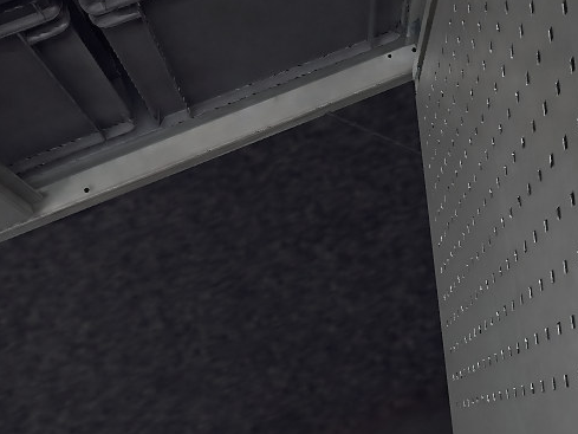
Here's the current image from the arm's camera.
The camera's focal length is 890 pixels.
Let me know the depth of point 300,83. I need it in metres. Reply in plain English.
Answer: The distance from the camera to point 300,83 is 1.40 meters.
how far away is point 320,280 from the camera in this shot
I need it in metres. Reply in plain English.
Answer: The camera sees point 320,280 at a depth of 1.38 meters.
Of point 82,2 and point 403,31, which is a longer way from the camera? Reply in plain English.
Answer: Of point 82,2 and point 403,31, the more distant from the viewpoint is point 403,31.
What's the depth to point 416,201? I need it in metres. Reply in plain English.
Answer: Relative to the camera, point 416,201 sits at a depth of 1.40 meters.
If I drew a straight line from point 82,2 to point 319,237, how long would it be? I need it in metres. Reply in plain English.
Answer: The segment joining point 82,2 and point 319,237 has a length of 0.54 meters.
